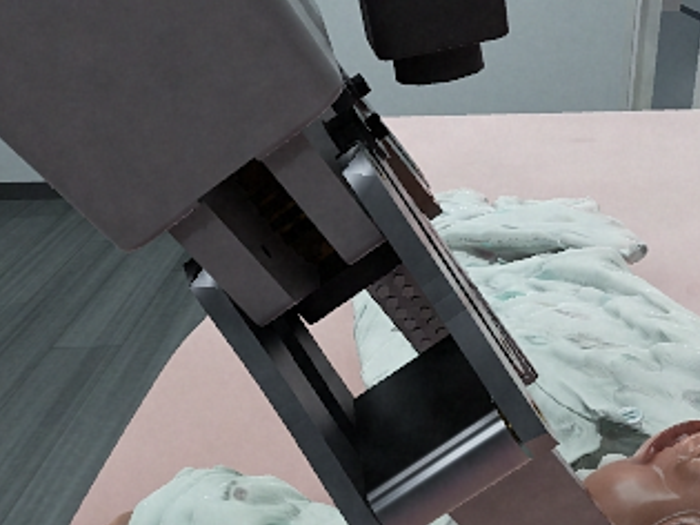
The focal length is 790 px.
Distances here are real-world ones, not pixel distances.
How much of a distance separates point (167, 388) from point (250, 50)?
0.412m

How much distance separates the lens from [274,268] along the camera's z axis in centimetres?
12.5

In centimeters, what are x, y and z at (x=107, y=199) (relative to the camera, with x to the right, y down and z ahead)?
(-3.1, -0.8, 11.3)

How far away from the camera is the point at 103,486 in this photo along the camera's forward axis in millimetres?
411

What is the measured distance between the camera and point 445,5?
13.9 cm

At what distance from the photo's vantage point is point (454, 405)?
0.120 metres

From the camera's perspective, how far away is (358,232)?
0.391ft

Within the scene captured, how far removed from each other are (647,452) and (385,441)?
0.144m

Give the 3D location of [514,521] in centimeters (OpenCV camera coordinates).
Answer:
(3.2, 5.1, 14.9)

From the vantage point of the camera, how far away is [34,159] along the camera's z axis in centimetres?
11.1

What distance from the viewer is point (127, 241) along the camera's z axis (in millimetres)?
116

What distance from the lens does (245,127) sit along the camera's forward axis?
11.0cm

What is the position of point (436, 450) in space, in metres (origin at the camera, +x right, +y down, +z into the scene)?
(0.013, 0.028, 0.114)

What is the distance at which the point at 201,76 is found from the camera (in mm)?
107
